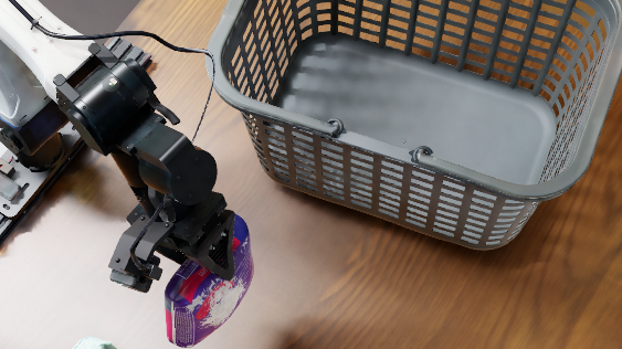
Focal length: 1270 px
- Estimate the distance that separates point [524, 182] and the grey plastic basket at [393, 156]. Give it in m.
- 0.32 m.
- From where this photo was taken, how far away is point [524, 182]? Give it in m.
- 1.65 m.
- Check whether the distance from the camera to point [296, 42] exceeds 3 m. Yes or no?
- No.
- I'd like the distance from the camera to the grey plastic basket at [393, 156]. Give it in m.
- 1.39 m.
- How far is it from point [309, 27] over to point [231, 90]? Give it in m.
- 0.32 m.
